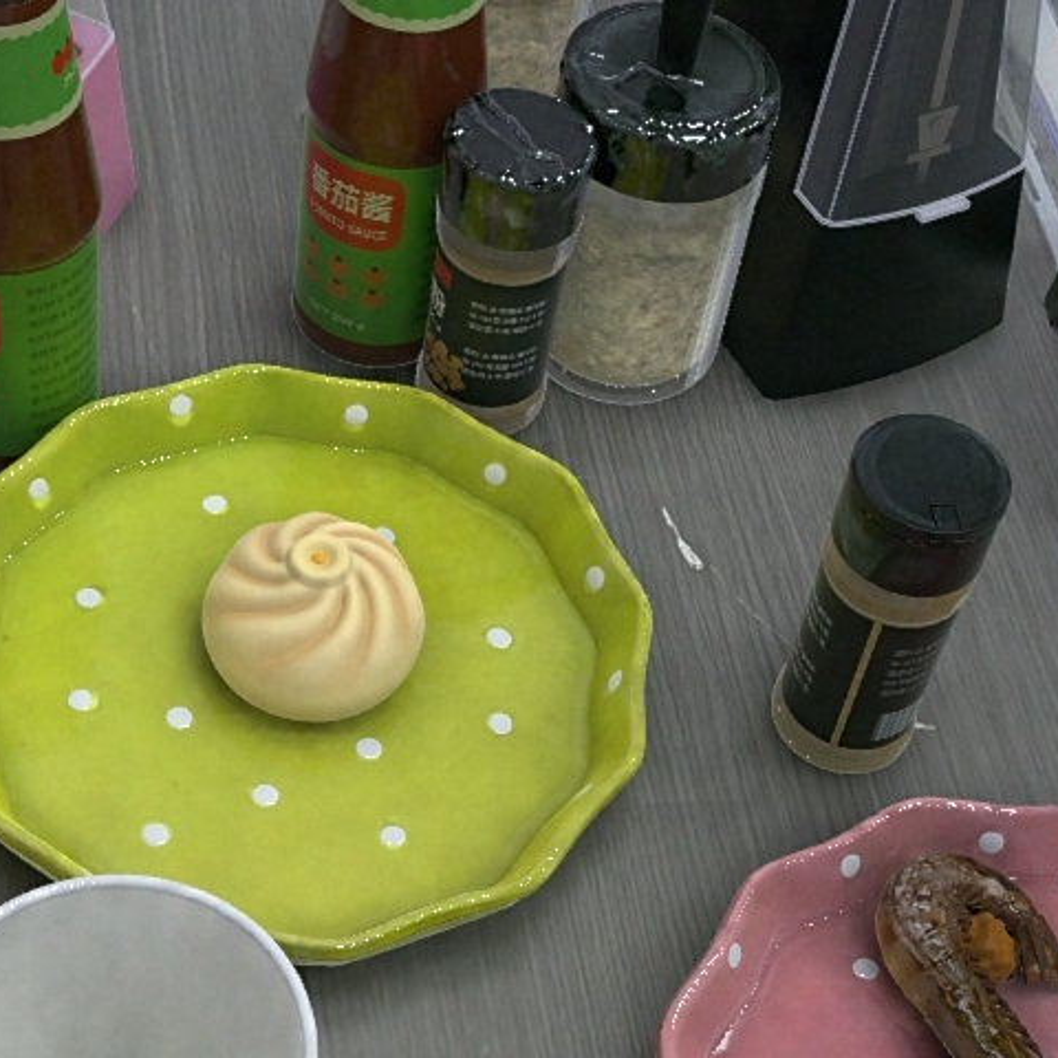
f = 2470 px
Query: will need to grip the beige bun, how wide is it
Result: It measures about 2.3 in.
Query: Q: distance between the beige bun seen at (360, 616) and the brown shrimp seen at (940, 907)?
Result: 6.6 in or so.
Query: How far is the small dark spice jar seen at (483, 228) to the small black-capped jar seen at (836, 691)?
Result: It comes to 6.3 in.
